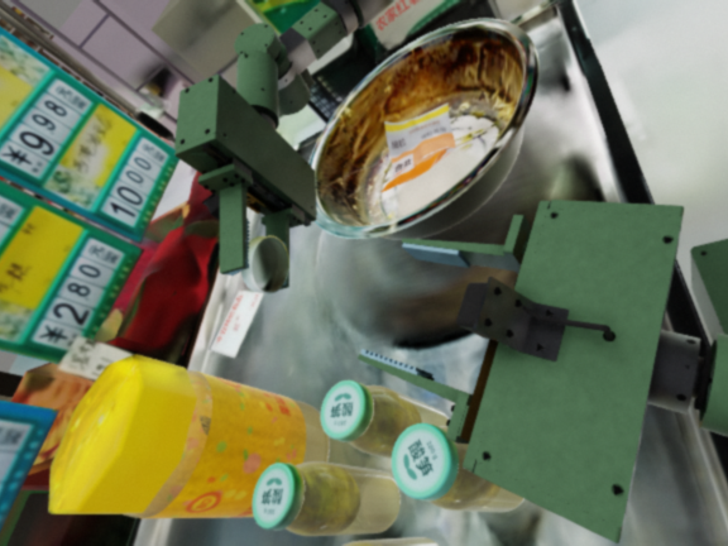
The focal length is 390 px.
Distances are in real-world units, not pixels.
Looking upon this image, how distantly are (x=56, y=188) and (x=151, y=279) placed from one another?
0.214 m

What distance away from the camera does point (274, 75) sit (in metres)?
0.449

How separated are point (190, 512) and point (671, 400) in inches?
17.43

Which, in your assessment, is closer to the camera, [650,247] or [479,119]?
[650,247]

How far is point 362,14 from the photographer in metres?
0.496

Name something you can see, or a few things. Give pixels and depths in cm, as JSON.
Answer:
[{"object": "filled jar", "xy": [322, 513], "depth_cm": 36.0}, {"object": "yellow plastic container", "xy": [111, 446], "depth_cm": 36.6}, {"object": "green price boards", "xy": [6, 263], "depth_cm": 62.0}]

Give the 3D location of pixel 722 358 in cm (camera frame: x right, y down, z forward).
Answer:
(14.8, 3.5, 14.8)

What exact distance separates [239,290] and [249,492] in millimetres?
496

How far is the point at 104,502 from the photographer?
1.183ft

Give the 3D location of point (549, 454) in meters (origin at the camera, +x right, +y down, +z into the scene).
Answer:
(0.085, 0.083, 0.171)

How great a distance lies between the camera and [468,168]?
61.5 centimetres

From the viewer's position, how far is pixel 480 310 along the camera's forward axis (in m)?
0.182

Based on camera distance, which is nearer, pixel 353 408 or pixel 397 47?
pixel 353 408

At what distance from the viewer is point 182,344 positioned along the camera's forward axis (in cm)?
80.4

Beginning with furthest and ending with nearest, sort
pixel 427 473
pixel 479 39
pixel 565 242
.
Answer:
1. pixel 479 39
2. pixel 427 473
3. pixel 565 242

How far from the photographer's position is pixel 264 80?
0.433m

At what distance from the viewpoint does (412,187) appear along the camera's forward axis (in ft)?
2.225

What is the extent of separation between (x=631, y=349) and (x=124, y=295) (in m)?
1.274
